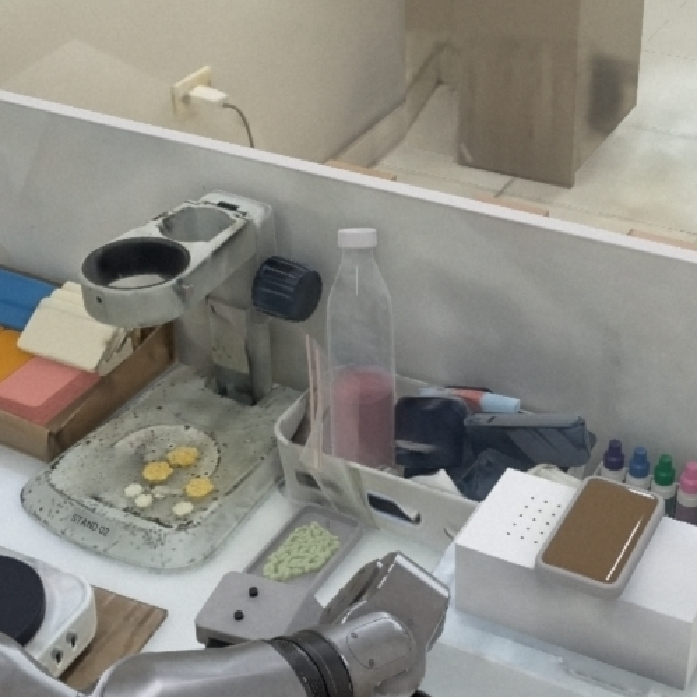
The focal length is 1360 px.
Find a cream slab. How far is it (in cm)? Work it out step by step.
Position in the image: (74, 333)
Opposite edges: (60, 361), (78, 305)
Apparent size = √((78 - 60)² + (361 - 305)²) = 59 px
Real size ≈ 5.6 cm
Distance = focal length × real size / apparent size = 1360 × 5.6 / 59 = 129.1 cm
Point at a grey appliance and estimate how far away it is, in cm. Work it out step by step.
Position in the image: (228, 231)
Opposite edges: (131, 565), (228, 193)
Apparent size = √((228 - 131)² + (565 - 193)²) = 384 px
Real size ≈ 31.0 cm
Distance = focal length × real size / apparent size = 1360 × 31.0 / 384 = 109.8 cm
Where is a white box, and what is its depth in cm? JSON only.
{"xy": [671, 647], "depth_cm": 84.5}
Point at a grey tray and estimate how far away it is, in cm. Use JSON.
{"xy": [320, 514], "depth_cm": 111.2}
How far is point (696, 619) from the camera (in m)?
0.836
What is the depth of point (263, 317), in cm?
117.2
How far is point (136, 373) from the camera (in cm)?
124.3
